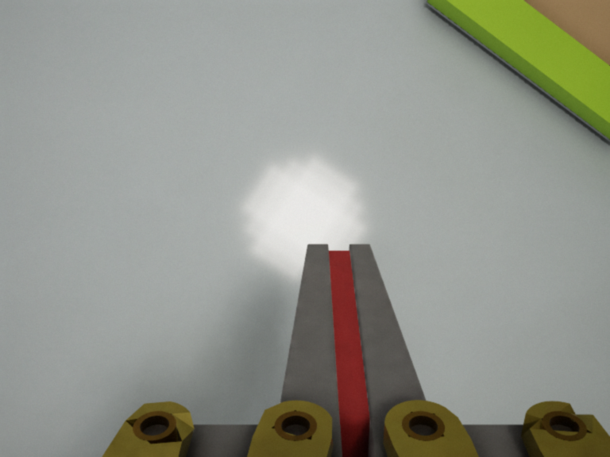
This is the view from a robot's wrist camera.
The z-distance from the camera to the spot at (125, 131) is twenty-seven centimetres.
Looking through the camera, the spot at (321, 181) is about twenty-eight centimetres away.
The distance from the camera to the spot at (162, 57) is twenty-eight centimetres.
The distance separating the spot at (125, 131) and the spot at (162, 57) is roughly three centimetres.
In this image, the depth of the spot at (55, 51) is roughly twenty-seven centimetres.
Straight-line distance, the spot at (258, 162) to the spot at (531, 234): eleven centimetres.
From where the picture was taken, the spot at (531, 234) is about twenty-nine centimetres away.
The spot at (258, 162) appears at a camera distance of twenty-eight centimetres.
